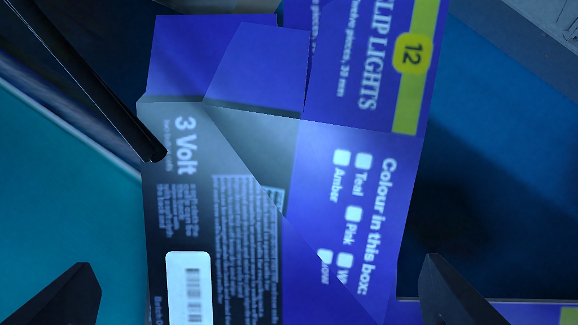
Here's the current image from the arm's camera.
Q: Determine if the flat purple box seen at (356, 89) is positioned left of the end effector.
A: no
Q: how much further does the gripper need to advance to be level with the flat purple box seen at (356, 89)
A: 3 cm
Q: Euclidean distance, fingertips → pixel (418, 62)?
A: 7 cm
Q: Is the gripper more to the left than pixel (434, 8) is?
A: yes
